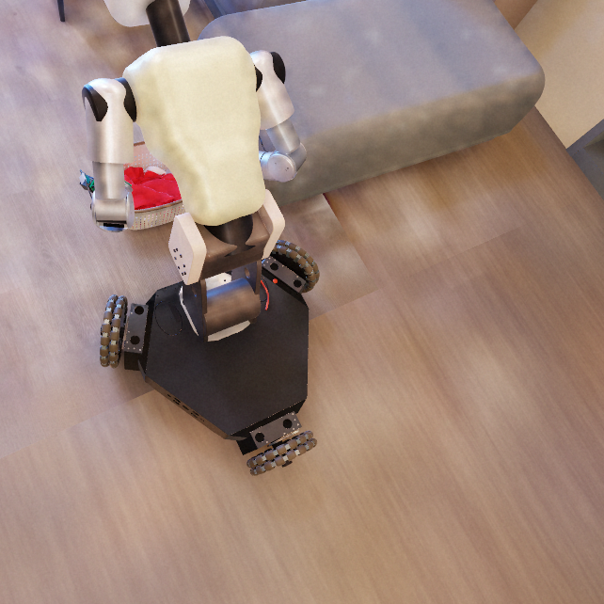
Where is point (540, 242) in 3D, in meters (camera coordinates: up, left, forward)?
(0.228, -0.922, 2.043)

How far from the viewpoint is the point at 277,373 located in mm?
1325

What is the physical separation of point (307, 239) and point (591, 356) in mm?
1139

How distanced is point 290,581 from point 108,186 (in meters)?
1.104

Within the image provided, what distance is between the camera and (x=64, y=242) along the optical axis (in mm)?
1416

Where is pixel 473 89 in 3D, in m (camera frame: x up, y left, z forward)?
(0.693, -0.549, 1.708)

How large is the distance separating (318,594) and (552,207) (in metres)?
1.753

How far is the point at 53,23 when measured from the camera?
5.602 ft

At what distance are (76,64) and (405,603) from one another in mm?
2045

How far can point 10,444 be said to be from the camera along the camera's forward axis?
3.815 ft

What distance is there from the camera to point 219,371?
127.5cm

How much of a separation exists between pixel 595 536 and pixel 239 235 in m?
1.512

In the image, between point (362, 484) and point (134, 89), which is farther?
point (362, 484)

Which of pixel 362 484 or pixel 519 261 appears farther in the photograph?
pixel 519 261

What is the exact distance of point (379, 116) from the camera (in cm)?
153.2

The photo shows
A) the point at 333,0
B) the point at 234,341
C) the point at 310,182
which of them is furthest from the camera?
the point at 333,0

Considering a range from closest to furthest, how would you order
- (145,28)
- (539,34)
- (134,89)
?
1. (134,89)
2. (145,28)
3. (539,34)

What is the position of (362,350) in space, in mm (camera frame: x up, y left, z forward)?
(-163, -189, 1606)

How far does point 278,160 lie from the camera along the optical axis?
45.71 inches

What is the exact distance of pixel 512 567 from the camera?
1489 millimetres

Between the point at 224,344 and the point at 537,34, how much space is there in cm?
196.3

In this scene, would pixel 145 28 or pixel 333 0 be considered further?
pixel 145 28

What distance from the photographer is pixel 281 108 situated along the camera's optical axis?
1085 millimetres
